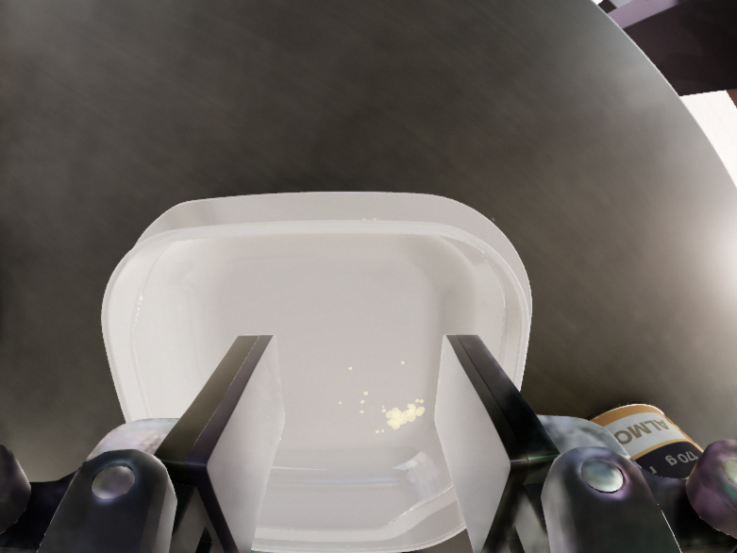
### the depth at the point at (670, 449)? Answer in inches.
Around 3.3 in.

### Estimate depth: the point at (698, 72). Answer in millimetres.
It's roughly 200 mm from the lens.

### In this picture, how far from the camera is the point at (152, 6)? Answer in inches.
That's 2.9 in.

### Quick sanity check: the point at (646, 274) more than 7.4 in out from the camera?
No

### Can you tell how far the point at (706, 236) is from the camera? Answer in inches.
That's 3.9 in.

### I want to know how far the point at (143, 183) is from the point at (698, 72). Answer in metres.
Straight line: 0.390 m.

